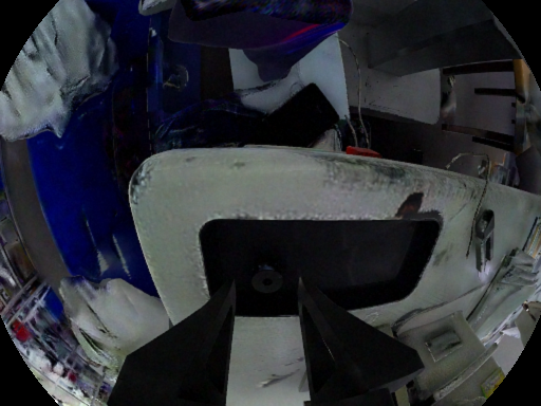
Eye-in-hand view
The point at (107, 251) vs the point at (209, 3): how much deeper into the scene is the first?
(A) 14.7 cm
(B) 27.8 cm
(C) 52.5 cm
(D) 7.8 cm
(C) 52.5 cm
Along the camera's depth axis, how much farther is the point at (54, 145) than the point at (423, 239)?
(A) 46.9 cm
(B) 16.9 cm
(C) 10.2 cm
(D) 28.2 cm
(D) 28.2 cm
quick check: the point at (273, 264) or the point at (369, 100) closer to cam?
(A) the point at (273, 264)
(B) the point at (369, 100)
(A) the point at (273, 264)
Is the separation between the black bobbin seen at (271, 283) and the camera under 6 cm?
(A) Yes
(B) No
(B) No
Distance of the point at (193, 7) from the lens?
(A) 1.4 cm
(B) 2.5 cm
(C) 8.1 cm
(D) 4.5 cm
(C) 8.1 cm
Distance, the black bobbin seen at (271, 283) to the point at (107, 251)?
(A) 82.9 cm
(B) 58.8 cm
(A) 82.9 cm
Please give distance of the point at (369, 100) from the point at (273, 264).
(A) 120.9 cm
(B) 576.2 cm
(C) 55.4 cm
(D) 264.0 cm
(C) 55.4 cm
